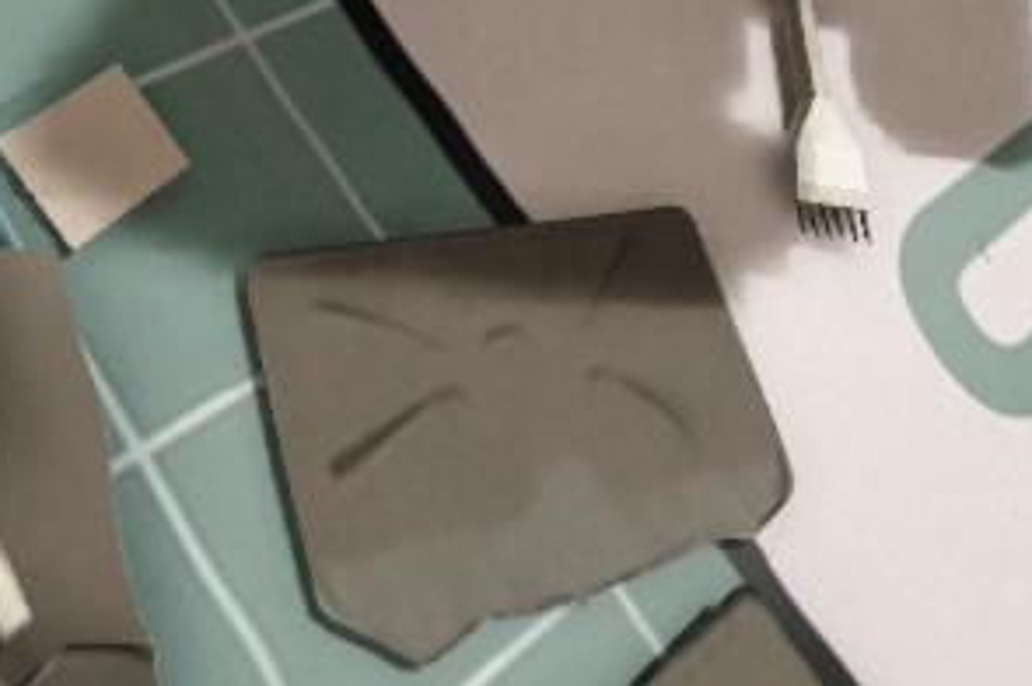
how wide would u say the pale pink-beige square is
0.027 metres

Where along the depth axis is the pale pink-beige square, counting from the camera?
0.197 metres

